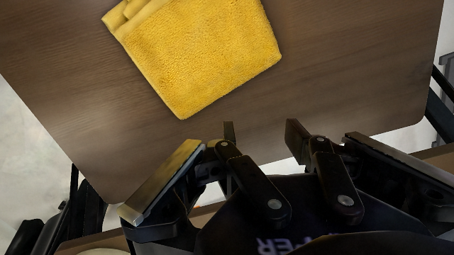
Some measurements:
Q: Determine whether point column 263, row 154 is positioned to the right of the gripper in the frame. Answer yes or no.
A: Yes.
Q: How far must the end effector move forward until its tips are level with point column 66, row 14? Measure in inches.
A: Approx. 6.3 inches.
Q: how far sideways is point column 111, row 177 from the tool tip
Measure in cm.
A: Left: 24.0 centimeters.
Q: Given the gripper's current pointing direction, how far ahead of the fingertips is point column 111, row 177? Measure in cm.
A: Approx. 18.0 centimeters.
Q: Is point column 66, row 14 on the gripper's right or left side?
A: Left.
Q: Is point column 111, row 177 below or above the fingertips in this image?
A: Below.
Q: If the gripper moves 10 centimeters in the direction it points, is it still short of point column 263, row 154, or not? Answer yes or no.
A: Yes.
